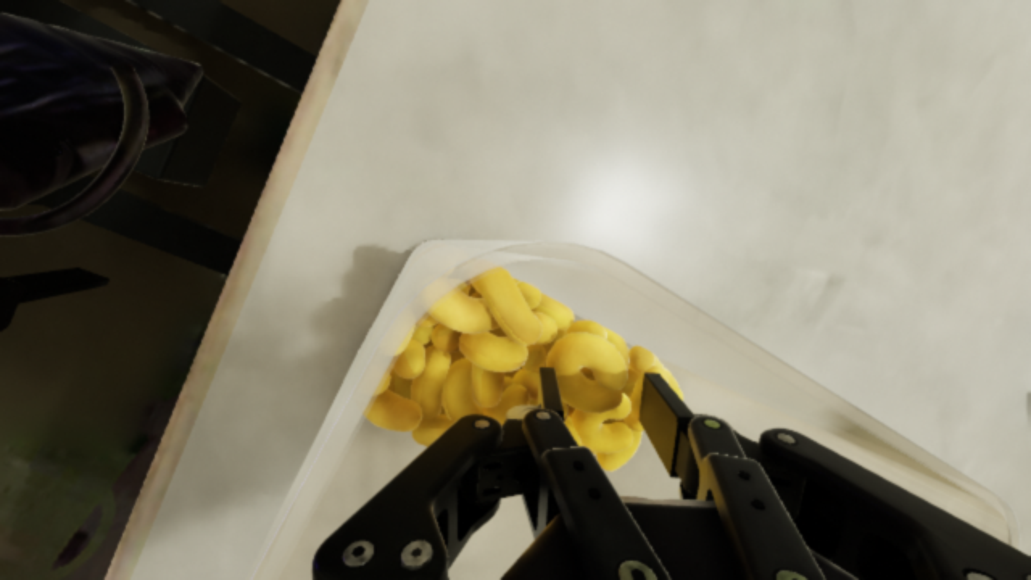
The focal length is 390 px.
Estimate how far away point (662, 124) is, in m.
0.21
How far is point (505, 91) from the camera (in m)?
0.19
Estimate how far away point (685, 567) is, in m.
0.07
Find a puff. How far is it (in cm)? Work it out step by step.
Location: (601, 395)
Edges: (572, 333), (606, 410)
Apparent span = √((606 − 572)² + (410 − 333)²) = 84 px
Real span ≈ 3.6 cm
Distance = focal length × real span ÷ apparent span = 390 × 3.6 ÷ 84 = 16.7 cm
